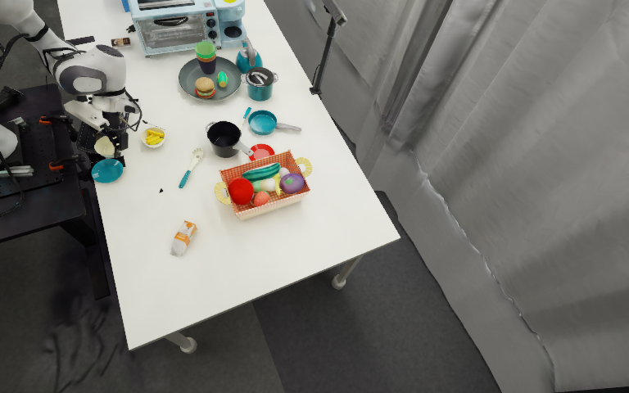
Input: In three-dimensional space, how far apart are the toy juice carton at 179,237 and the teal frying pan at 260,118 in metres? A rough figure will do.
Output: approximately 0.6 meters
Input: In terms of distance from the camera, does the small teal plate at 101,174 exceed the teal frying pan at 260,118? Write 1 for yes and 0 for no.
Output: 0
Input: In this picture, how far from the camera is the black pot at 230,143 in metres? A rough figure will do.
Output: approximately 1.3 meters
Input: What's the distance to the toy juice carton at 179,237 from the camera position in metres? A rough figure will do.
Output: approximately 1.1 meters
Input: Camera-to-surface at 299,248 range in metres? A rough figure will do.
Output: approximately 1.2 meters
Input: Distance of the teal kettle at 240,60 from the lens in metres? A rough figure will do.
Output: approximately 1.5 meters
